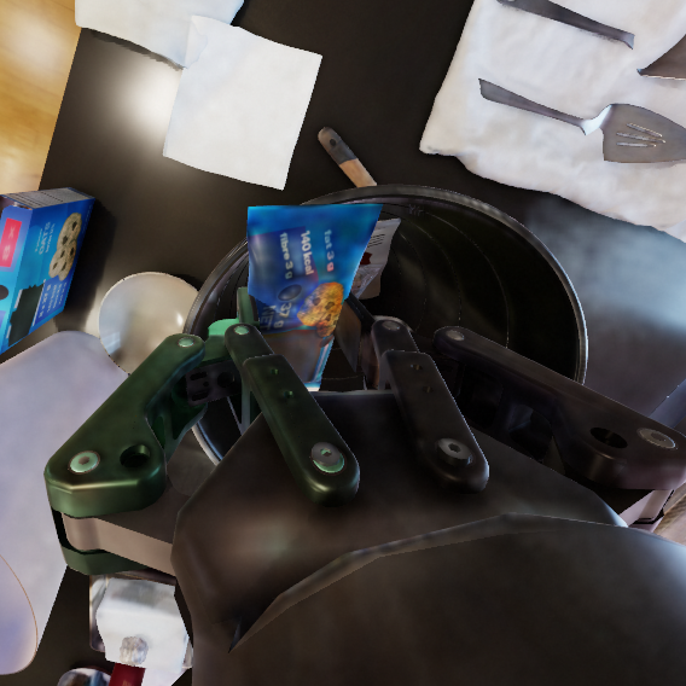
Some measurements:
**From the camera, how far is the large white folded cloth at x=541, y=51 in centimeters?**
approx. 44.3 cm

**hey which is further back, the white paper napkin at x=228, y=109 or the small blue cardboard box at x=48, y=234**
the white paper napkin

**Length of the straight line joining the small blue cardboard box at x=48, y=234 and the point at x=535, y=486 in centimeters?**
approx. 46.7 cm

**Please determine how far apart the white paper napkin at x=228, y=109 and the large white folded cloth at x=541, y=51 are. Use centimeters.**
approx. 36.2 cm

